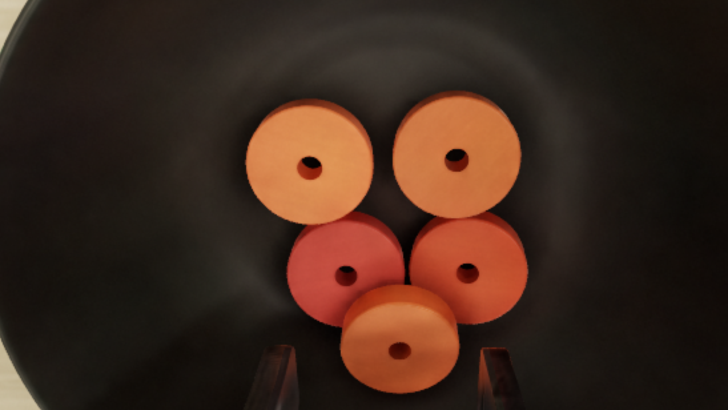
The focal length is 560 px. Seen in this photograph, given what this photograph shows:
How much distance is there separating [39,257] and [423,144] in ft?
0.321

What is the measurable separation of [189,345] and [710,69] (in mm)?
153

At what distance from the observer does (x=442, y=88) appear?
0.161 meters

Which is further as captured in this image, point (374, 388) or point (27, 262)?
point (374, 388)

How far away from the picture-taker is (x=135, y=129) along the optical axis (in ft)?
0.481

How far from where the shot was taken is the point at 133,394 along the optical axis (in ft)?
0.494

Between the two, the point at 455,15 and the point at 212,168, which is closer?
the point at 455,15

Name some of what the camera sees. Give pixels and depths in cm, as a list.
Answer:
- orange ring (393, 326): 16.5 cm
- red disc (503, 257): 16.6 cm

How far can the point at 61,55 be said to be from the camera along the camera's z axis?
0.112 m

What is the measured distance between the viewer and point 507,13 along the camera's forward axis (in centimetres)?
14.5

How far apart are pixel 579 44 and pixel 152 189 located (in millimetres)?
122

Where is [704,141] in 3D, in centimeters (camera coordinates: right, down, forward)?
(8.0, -1.5, 12.6)

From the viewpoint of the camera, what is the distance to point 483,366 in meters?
0.141

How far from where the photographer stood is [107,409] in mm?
143

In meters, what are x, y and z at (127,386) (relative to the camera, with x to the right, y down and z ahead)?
(-0.061, 0.047, 0.150)

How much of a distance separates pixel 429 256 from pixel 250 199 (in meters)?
0.059

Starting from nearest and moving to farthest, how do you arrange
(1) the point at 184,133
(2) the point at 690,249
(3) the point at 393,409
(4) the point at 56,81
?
(4) the point at 56,81 < (2) the point at 690,249 < (1) the point at 184,133 < (3) the point at 393,409

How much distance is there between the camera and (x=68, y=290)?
13.9cm
